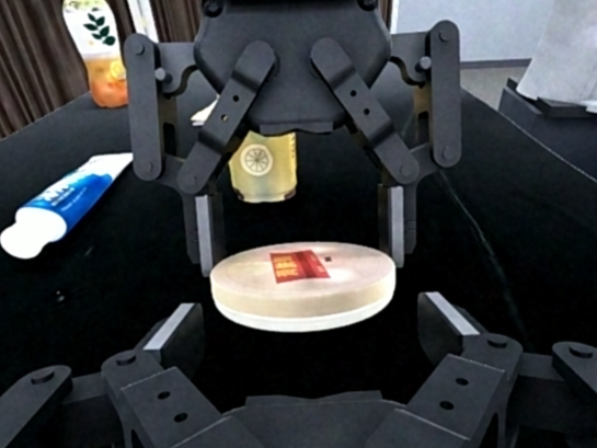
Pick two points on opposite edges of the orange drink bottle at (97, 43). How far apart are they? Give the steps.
Physical span ≈ 6.2 cm
Opposite edges: (79, 50), (117, 36)
Span in pixels = √((117 − 79)² + (50 − 36)²) = 40 px
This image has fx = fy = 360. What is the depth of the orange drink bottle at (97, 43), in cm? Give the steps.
Depth = focal length × physical span / span in pixels = 360 × 6.2 / 40 = 55.8 cm
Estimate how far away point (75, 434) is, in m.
0.090
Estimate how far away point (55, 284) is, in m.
0.259
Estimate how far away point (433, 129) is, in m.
0.153
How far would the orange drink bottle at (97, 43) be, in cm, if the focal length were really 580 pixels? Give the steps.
Depth = focal length × physical span / span in pixels = 580 × 6.2 / 40 = 89.9 cm
